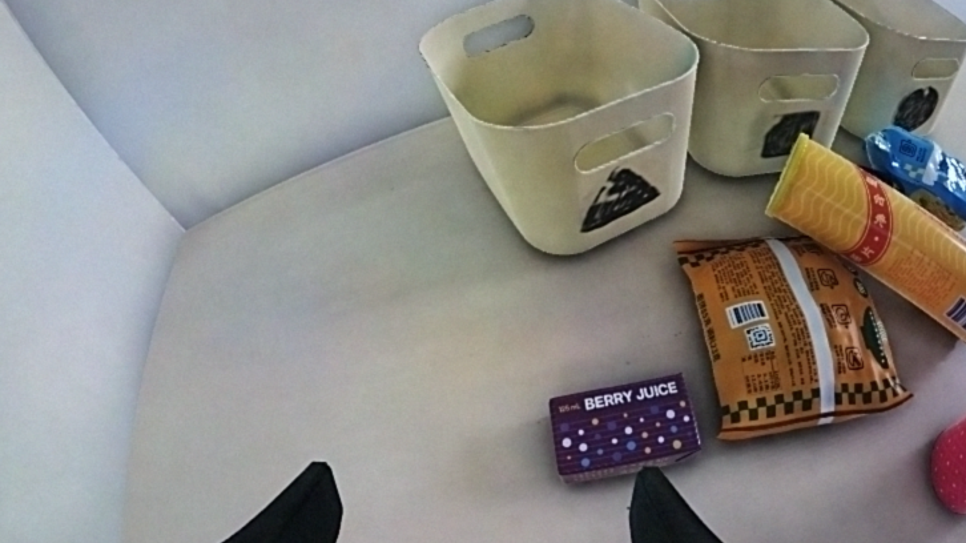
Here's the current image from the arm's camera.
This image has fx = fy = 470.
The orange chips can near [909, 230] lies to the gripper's right.
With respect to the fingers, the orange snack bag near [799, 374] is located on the right.
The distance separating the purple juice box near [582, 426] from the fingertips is 16.5cm.
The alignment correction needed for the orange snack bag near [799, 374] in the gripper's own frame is 18.9cm to the right and 4.4cm down.
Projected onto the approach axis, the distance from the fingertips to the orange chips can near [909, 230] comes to 14.7cm.
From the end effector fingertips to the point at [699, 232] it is 32.0cm.
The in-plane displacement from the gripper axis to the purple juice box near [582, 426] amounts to 5.1cm to the right and 8.0cm down.
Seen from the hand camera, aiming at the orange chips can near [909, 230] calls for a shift up.
